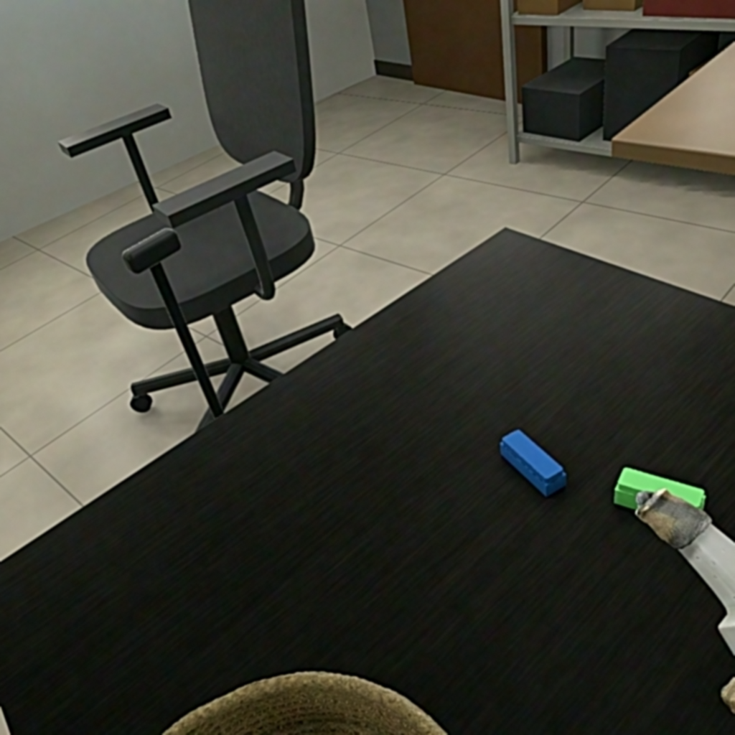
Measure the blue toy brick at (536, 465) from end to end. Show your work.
True size ~ 5.8 cm
Endpoints: (505, 436), (560, 488)
Apparent size = sqrt((560 - 505)**2 + (488 - 436)**2) = 76 px
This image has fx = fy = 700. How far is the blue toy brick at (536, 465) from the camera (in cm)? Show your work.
Distance = focal length * true size / apparent size = 700 * 5.8 / 76 = 53.4 cm
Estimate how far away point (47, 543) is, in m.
0.578
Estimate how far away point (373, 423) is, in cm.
61.9
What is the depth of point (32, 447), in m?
1.885
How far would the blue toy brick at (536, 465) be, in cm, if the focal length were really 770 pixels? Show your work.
Distance = focal length * true size / apparent size = 770 * 5.8 / 76 = 58.8 cm
